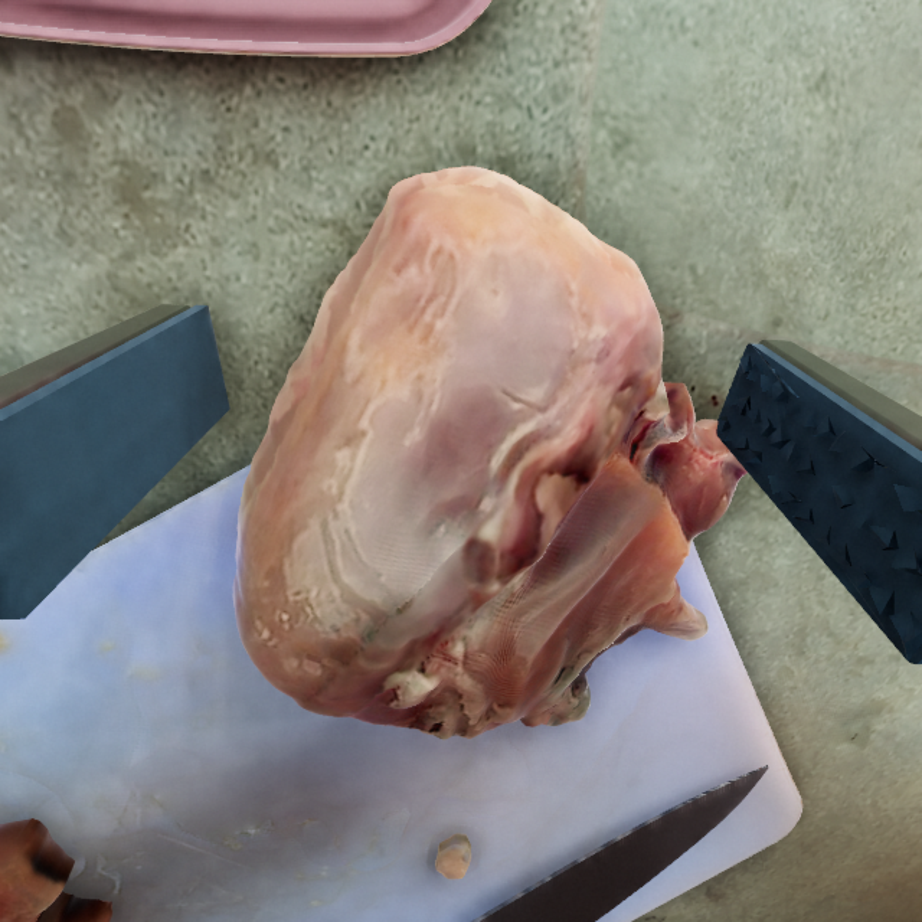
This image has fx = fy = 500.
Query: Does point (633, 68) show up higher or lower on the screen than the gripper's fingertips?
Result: Higher
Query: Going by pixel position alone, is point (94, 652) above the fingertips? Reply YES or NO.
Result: NO
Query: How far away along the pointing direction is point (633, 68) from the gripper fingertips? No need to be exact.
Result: 5 cm
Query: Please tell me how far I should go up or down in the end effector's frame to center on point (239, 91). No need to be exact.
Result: Up by 5 cm
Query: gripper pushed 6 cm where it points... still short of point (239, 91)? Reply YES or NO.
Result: NO
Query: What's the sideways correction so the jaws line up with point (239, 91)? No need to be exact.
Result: Left by 5 cm
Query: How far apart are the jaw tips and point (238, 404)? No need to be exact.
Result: 6 cm
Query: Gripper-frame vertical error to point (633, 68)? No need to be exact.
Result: Up by 5 cm
